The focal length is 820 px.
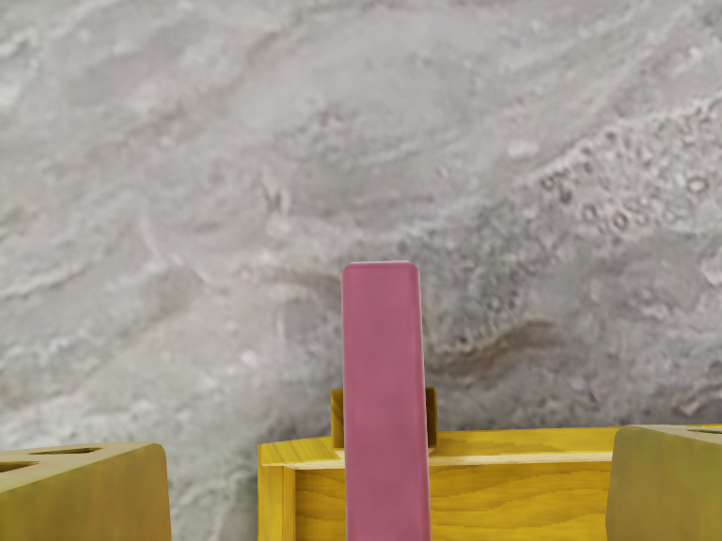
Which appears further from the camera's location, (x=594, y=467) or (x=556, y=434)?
(x=594, y=467)

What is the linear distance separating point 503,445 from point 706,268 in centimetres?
8.5

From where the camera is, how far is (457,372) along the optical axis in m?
0.184

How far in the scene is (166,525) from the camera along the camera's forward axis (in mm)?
90

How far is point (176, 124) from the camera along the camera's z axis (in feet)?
0.659

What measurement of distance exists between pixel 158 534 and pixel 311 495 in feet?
0.283

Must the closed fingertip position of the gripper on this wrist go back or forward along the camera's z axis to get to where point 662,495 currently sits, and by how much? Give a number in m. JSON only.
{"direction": "back", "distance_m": 0.019}

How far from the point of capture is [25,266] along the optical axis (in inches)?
7.56

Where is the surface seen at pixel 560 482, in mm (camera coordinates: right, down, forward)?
(41, 44, 170)

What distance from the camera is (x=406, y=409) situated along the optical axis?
98 millimetres

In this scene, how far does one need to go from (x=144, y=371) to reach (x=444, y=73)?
3.98 inches

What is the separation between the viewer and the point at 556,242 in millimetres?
191

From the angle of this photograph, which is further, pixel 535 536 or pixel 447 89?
pixel 447 89

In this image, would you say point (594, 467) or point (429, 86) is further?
point (429, 86)

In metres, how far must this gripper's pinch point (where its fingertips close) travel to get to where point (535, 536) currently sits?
0.085

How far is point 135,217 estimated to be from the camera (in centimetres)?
19.5

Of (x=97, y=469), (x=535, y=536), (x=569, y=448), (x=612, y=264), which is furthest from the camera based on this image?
(x=612, y=264)

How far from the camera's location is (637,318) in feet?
0.611

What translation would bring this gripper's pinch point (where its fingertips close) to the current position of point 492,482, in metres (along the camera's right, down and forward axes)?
(0.024, 0.021, 0.075)

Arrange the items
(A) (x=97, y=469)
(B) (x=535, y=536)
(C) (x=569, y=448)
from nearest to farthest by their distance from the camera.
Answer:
(A) (x=97, y=469), (C) (x=569, y=448), (B) (x=535, y=536)

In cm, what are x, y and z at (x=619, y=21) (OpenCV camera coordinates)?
(6.5, -6.2, 20.6)

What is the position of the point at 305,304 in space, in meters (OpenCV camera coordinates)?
(-0.013, 0.008, 0.188)

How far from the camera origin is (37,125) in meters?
0.202

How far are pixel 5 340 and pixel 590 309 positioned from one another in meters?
0.133

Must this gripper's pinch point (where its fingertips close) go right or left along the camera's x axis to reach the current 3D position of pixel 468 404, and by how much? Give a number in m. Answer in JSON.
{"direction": "right", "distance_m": 0.020}

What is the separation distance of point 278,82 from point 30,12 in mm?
67

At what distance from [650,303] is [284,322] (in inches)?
3.27
